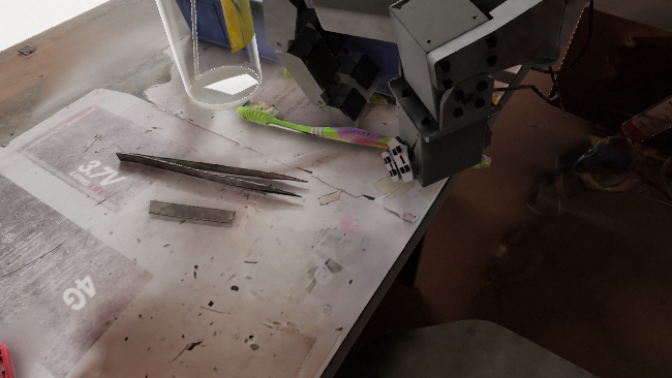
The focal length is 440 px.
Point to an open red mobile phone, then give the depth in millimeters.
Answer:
(4,357), 216 millimeters

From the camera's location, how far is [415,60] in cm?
16.7

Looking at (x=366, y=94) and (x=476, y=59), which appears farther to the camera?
(x=366, y=94)

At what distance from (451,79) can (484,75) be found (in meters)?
0.015

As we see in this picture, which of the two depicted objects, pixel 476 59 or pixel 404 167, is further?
pixel 404 167

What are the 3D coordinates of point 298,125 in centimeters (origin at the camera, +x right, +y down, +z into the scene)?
(-2.9, -4.9, 33.7)

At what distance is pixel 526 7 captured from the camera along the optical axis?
0.147 metres

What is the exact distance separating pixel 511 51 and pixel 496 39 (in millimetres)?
14

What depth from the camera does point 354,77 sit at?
334 millimetres

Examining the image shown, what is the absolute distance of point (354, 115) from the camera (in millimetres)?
328

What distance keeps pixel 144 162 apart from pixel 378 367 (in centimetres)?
42.8

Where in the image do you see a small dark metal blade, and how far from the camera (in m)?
(180,212), 0.289 m

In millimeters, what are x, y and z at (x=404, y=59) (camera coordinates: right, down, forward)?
(28, -53, 181)

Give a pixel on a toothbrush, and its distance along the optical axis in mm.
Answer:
[356,134], 325 mm

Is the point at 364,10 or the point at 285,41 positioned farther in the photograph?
the point at 285,41

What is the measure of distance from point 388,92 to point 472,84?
8.21 inches

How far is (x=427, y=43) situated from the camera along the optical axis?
151 millimetres

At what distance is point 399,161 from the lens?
228 mm

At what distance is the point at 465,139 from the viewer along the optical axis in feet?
0.669

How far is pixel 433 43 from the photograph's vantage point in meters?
0.150

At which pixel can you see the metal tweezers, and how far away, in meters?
(180,164), 0.316 meters
